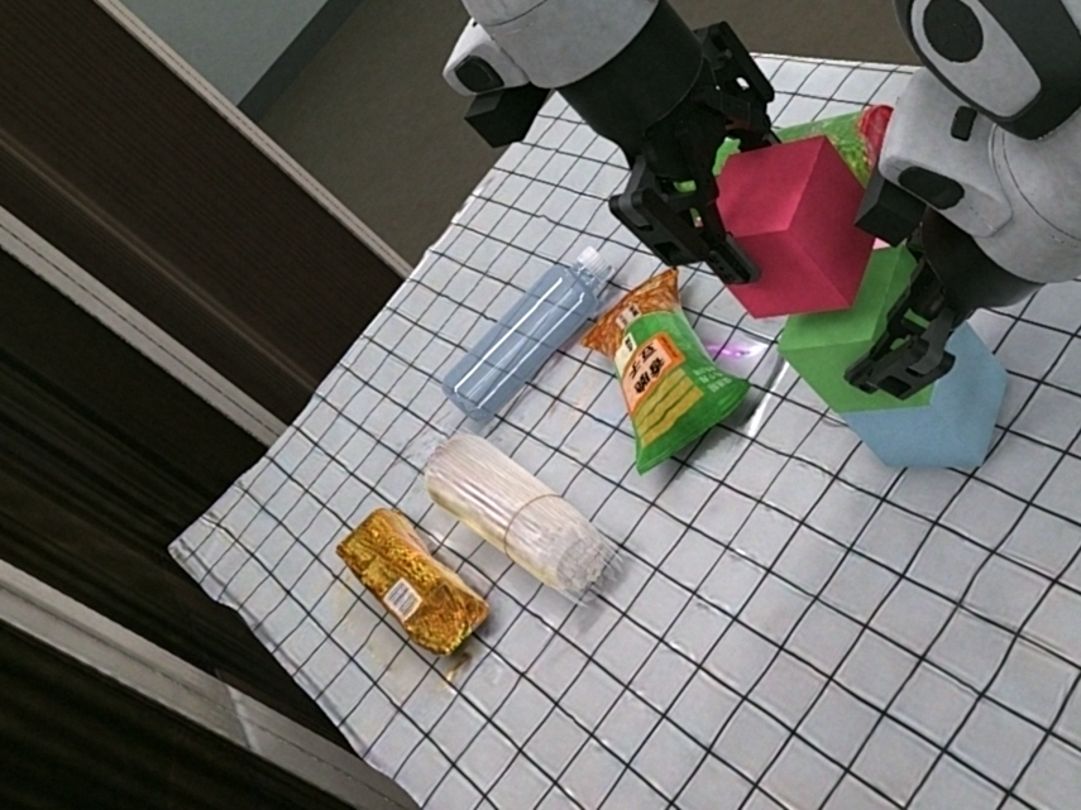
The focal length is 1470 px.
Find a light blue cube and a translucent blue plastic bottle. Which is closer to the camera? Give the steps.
Light blue cube: at (912, 436), depth ≈ 91.7 cm
Translucent blue plastic bottle: at (474, 391), depth ≈ 125.2 cm
Compare the depths: 91.7 < 125.2
Answer: light blue cube
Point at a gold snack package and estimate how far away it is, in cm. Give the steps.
Position in the image: (402, 564)
Opposite edges: (384, 607), (436, 559)
Size in the image = √((436 - 384)² + (607 - 559)²) = 71 px
True size ≈ 5.6 cm
Distance from the camera = focal length · true size / size in the image = 1470 · 5.6 / 71 = 115.9 cm
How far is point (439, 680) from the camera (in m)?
1.111
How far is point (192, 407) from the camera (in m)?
1.773
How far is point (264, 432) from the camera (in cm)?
186.4
